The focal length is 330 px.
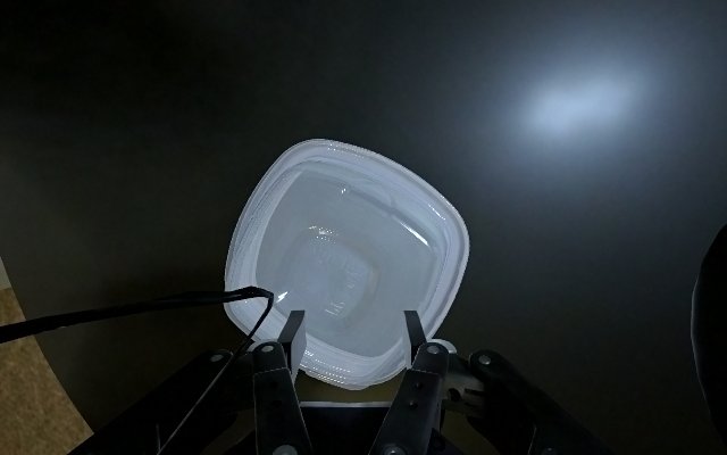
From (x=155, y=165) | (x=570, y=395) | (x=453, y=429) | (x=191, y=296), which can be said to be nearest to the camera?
(x=191, y=296)

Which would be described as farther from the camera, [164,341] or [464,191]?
[164,341]

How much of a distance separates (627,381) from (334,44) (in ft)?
1.164

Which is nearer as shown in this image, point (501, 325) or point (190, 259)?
point (501, 325)

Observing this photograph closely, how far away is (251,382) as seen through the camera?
0.125m

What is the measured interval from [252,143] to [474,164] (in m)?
0.189

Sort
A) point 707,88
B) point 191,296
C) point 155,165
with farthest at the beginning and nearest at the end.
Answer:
point 155,165, point 707,88, point 191,296

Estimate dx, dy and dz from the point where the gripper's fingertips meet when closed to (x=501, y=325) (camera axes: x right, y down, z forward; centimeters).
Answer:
(11.9, 2.8, 9.1)

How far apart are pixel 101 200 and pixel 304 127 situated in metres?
0.220

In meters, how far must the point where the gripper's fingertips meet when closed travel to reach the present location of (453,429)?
0.184

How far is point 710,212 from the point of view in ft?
0.773

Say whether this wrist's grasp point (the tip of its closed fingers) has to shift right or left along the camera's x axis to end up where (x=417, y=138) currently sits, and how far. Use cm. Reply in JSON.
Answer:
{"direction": "right", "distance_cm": 4.9}

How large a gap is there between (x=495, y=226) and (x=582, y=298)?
8.6 centimetres

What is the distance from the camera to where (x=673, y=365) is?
25.1 cm

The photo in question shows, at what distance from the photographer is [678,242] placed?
0.241 metres

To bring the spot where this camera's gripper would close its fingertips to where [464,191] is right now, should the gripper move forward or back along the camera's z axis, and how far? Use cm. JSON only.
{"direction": "forward", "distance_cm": 8.4}

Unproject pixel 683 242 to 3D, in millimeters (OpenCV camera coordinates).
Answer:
(234, 11, 241)

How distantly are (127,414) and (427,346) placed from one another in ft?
0.334

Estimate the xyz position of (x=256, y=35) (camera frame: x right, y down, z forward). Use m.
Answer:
(-0.091, -0.162, 0.279)

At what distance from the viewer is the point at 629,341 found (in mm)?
255

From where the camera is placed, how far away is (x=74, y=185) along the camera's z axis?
1.076 ft

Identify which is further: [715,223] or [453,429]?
[453,429]

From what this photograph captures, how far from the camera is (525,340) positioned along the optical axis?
26.8cm

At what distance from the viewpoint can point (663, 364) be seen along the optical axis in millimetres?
252

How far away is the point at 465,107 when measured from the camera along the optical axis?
10.10 inches

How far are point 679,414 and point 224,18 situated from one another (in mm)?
487

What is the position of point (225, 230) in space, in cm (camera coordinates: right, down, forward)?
(-12.8, 0.3, 30.4)
